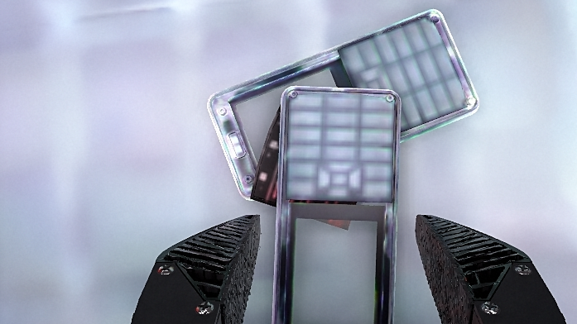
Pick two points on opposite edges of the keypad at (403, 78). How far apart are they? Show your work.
Real span ≈ 5.0 cm
Edges: (385, 31), (421, 124)
Apparent span = √((421 − 385)² + (124 − 31)²) = 100 px
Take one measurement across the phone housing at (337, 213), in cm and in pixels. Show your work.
Real span ≈ 5.6 cm
Edges: (276, 211), (397, 215)
Apparent span = √((397 − 276)² + (215 − 211)²) = 121 px
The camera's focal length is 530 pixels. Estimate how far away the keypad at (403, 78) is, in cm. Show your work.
Depth = focal length × real span / apparent span = 530 × 5.0 / 100 = 26.5 cm
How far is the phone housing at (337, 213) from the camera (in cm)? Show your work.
Depth = focal length × real span / apparent span = 530 × 5.6 / 121 = 24.5 cm
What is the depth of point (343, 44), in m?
0.258
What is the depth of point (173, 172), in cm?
25.8
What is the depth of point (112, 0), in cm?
26.8
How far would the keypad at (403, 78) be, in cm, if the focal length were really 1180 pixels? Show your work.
Depth = focal length × real span / apparent span = 1180 × 5.0 / 100 = 59.0 cm
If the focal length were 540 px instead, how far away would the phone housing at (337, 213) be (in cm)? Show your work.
Depth = focal length × real span / apparent span = 540 × 5.6 / 121 = 25.0 cm
